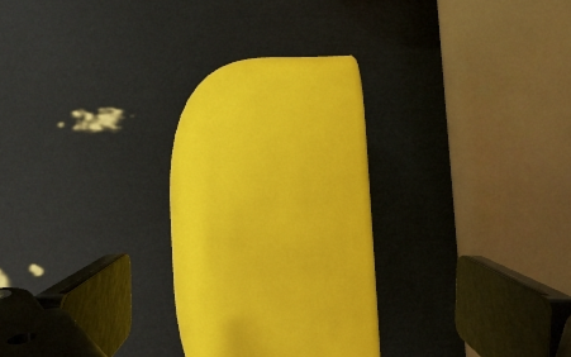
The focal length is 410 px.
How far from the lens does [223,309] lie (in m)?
0.148

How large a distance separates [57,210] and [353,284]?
162 millimetres

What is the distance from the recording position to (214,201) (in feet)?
0.494

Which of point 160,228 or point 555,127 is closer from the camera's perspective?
point 555,127

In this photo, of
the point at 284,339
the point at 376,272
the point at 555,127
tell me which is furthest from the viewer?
the point at 376,272

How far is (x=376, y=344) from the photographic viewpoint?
0.520 feet

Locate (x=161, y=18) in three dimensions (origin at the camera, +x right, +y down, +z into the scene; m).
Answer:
(-0.071, -0.091, 0.233)

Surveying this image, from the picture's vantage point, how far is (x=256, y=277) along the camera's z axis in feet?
0.489

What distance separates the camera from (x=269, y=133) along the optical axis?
154 mm

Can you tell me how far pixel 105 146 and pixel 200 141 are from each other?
9.6cm

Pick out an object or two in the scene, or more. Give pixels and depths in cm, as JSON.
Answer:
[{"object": "yellow sponge", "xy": [272, 279], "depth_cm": 15.0}]

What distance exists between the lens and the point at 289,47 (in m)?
0.245

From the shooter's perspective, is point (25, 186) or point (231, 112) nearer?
point (231, 112)

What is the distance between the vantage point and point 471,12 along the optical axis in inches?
8.33

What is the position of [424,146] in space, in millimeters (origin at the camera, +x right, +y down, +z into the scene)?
(85, -20, 255)

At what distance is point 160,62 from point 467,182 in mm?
179

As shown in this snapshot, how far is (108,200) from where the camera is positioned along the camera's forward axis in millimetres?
220

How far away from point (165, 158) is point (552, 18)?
19.9 cm
